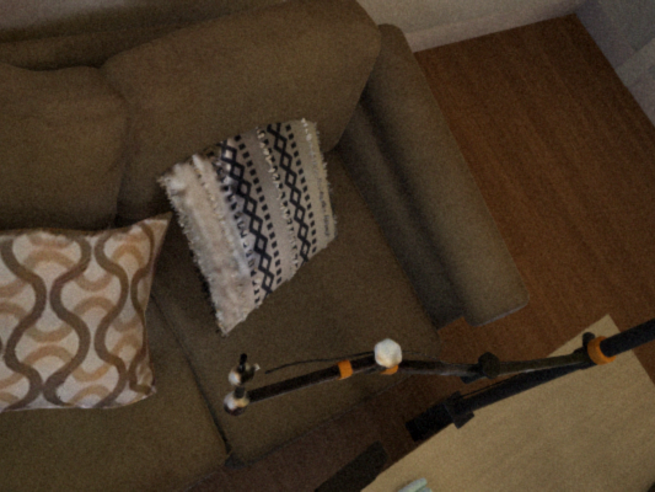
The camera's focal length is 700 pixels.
[INFO] depth to the wavy patterned cushion at 85,319 (m): 1.4
[INFO] range to the textured cushion at 269,206 (m): 1.7
[INFO] lens-to-point 309,477 distance (m): 2.1
[INFO] farther of point 347,190 and point 210,327: point 347,190
